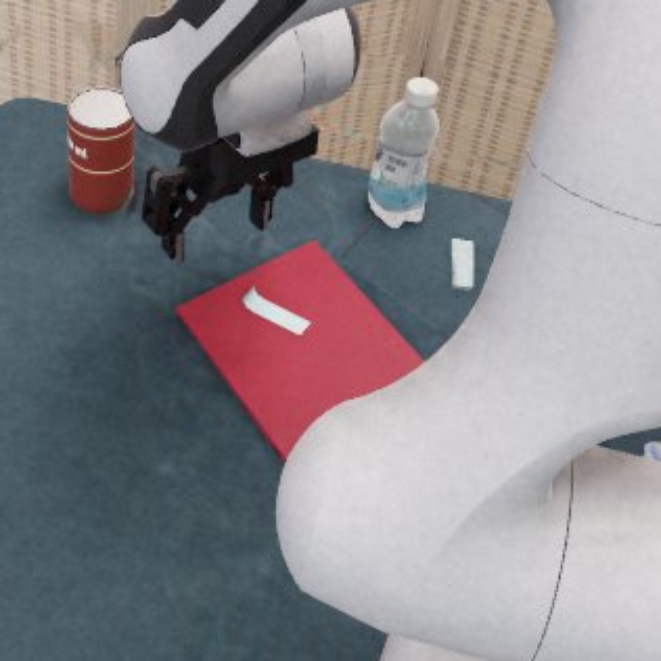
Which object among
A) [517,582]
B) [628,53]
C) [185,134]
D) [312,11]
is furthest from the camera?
[185,134]

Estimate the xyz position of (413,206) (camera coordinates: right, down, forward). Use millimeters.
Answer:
(84, -128, 1222)

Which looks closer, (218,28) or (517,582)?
(517,582)

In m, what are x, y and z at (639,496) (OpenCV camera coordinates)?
(0.137, 0.073, 0.557)

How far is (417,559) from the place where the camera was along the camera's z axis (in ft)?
1.778

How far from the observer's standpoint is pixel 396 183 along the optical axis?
119.9cm

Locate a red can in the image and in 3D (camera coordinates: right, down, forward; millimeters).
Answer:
(97, 168), at (-229, -158, 1139)

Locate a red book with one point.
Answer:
(270, 356)

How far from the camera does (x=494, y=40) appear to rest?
5.998ft

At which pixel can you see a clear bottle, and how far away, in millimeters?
(392, 153), 1176 millimeters

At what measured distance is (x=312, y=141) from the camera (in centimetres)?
97.2

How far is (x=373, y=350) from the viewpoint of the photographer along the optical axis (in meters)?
1.083

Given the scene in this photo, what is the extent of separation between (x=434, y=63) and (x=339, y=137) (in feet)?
0.634

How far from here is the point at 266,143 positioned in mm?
925

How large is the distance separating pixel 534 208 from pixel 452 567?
0.164m

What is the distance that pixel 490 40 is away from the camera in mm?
1831

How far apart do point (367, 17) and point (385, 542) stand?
135.2 centimetres

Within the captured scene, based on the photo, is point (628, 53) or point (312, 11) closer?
point (628, 53)

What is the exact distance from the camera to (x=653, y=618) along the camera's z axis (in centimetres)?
54.1

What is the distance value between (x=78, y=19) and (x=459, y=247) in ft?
2.311
